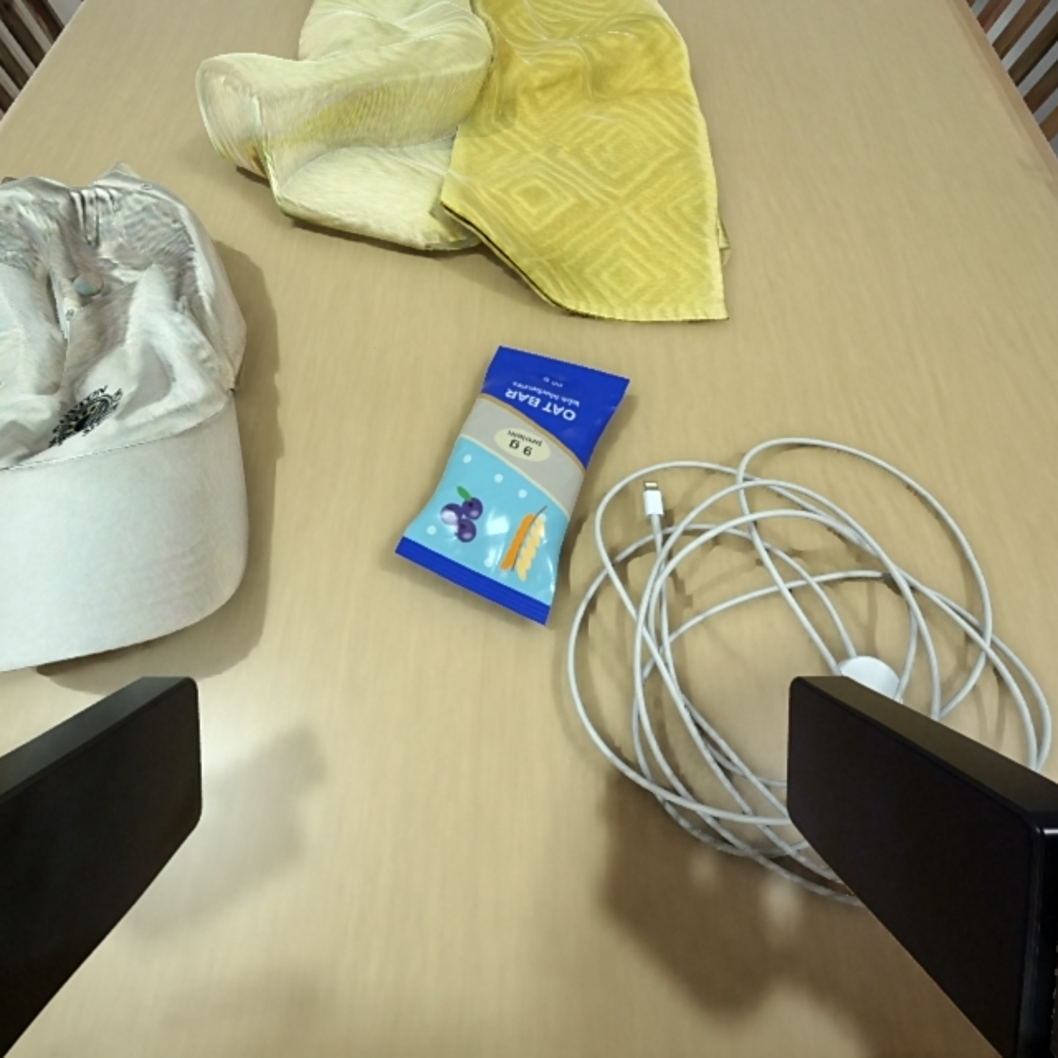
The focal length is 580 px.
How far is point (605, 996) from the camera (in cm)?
20.1
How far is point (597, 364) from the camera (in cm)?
32.2
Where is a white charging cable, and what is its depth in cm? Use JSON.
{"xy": [934, 678], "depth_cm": 23.3}
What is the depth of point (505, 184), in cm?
36.0
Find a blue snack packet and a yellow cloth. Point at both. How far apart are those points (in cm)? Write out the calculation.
Blue snack packet: at (516, 465), depth ≈ 26.6 cm
Yellow cloth: at (609, 96), depth ≈ 41.3 cm
Difference in the image plane ≈ 28.9 cm
Depth difference = 41.3 - 26.6 = 14.7 cm
Total distance = sqrt(difference in the image plane^2 + depth difference^2) = sqrt(28.9^2 + 14.7^2) = 32.4 cm
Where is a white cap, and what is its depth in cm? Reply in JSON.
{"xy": [164, 343], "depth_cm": 25.3}
